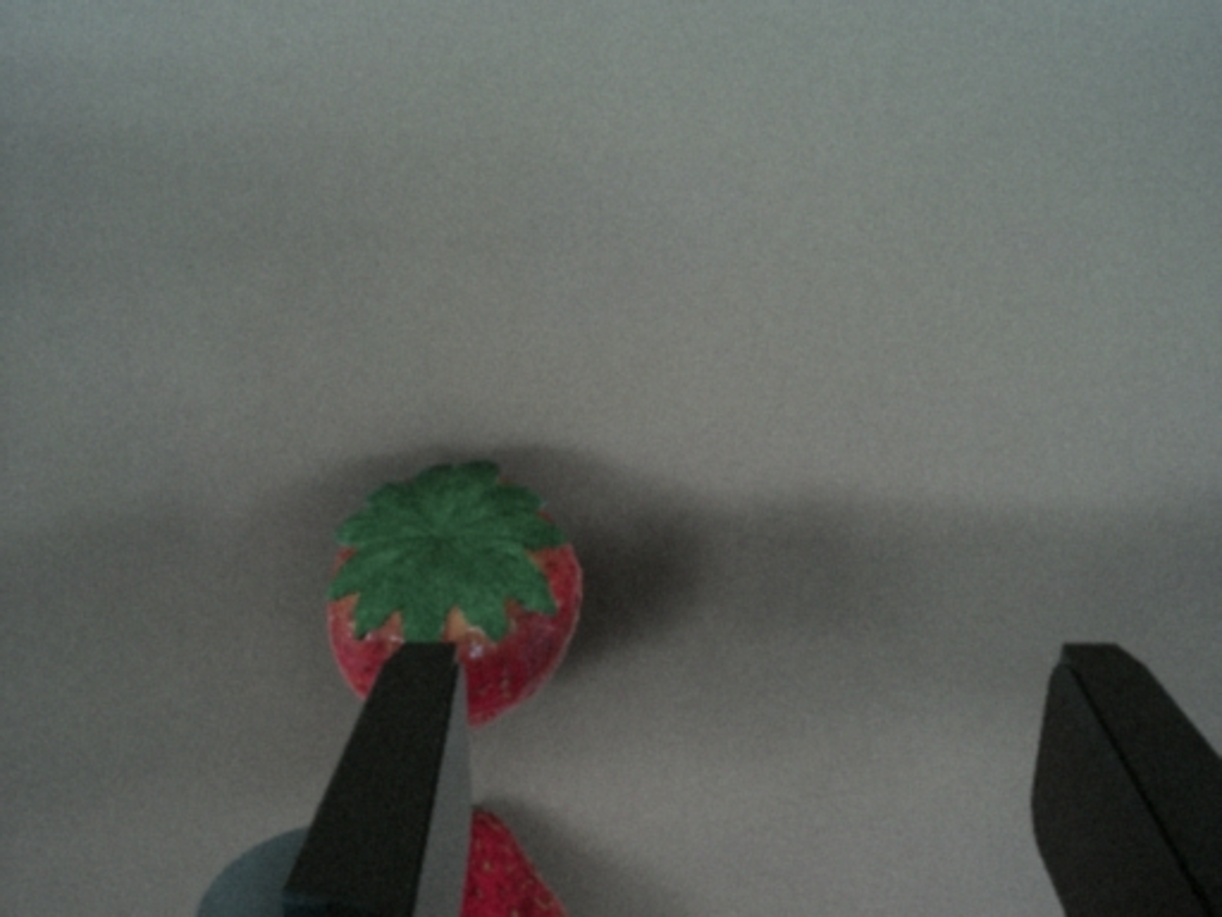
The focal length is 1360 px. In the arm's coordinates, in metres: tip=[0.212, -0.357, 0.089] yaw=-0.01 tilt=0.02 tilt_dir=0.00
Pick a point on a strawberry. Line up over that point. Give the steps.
Strawberry: pixel (471, 581)
Where the gripper would land: (710, 501)
Offset right in the picture ~ -0.030 m
Offset up in the picture ~ 0.005 m (measured in the arm's xy plane; from this camera angle, the point appears below the landing spot)
Picture right, in the arm's axes = (cos(yaw), sin(yaw)) = (cos(-0.01), sin(-0.01)) = (1.000, -0.010)
Picture up, in the arm's axes = (-sin(yaw), cos(yaw)) = (0.010, 1.000)
Move = offset right * picture right + offset up * picture up = -0.030 * (1.000, -0.010) + 0.005 * (0.010, 1.000) = (-0.030, 0.005) m
Target = tip + move = (0.212, -0.357) + (-0.030, 0.005) = (0.182, -0.352) m
Length of the move = sqrt((-0.030)**2 + 0.005**2) = 0.030 m
Lined up before moving (within 0.02 m)? 0.030 >= 0.02, so no
